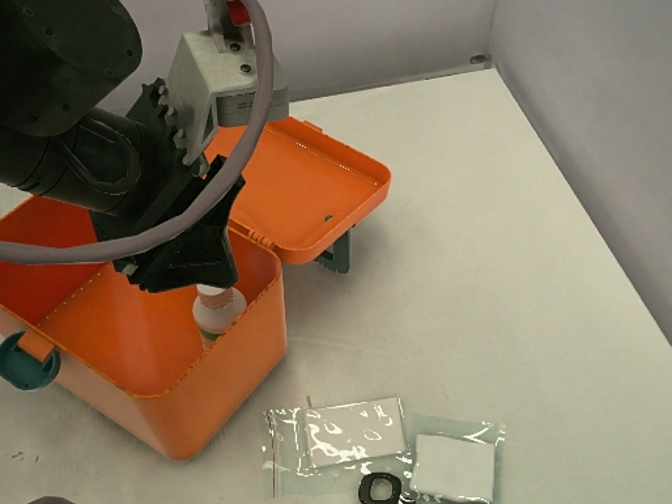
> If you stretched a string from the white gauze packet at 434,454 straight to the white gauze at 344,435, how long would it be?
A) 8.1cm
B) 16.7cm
A)
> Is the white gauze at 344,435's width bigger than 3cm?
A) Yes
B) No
A)
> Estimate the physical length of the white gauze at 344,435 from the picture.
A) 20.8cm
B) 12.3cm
B)
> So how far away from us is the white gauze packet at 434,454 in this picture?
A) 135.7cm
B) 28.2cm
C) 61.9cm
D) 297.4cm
C)
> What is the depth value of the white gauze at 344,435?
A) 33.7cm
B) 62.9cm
B)
